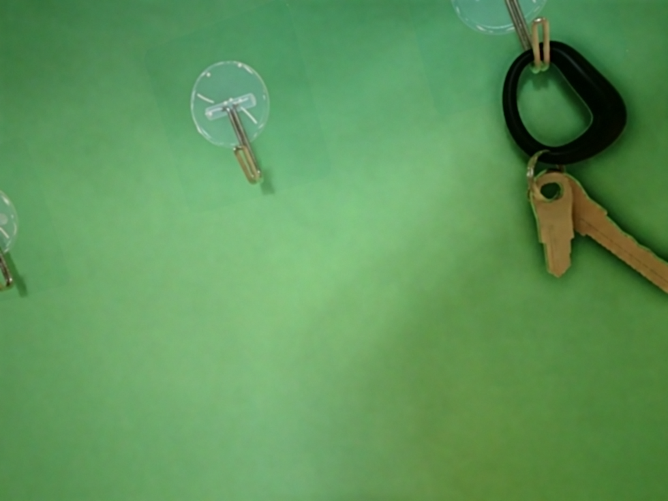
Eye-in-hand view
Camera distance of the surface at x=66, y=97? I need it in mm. about 211 mm
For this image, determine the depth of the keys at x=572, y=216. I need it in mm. about 166 mm
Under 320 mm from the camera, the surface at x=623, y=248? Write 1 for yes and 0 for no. 1
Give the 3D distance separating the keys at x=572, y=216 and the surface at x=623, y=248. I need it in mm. about 16 mm
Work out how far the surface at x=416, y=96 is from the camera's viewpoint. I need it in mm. about 179 mm
